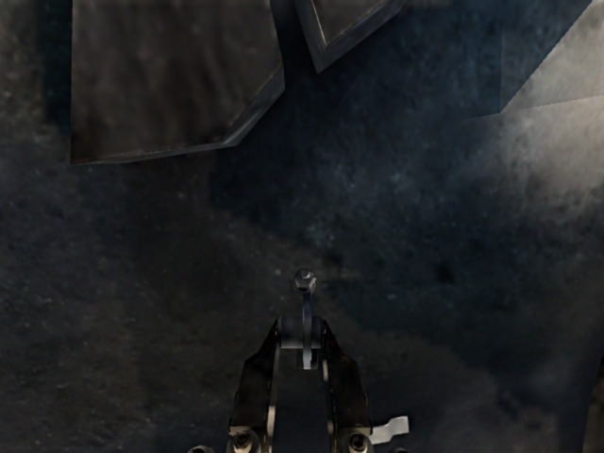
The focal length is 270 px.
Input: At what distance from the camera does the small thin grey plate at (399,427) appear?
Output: About 228 millimetres from the camera.
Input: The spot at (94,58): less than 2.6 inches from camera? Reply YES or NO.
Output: NO.
